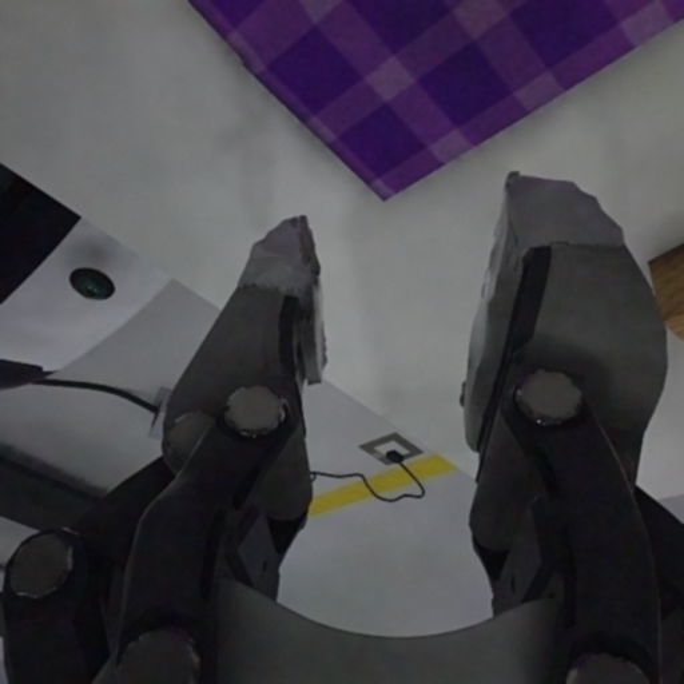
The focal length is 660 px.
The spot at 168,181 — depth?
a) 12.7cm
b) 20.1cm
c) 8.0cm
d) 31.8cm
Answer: d
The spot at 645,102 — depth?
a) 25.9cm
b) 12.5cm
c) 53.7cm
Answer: a
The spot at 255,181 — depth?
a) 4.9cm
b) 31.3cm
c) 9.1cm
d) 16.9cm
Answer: b
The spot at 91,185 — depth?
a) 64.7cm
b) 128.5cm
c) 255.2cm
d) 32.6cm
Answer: d
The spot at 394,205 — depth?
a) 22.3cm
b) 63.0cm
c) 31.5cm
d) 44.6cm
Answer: c
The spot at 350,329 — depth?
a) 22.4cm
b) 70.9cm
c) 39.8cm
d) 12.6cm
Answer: c
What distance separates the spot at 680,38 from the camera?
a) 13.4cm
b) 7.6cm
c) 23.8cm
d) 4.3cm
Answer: c
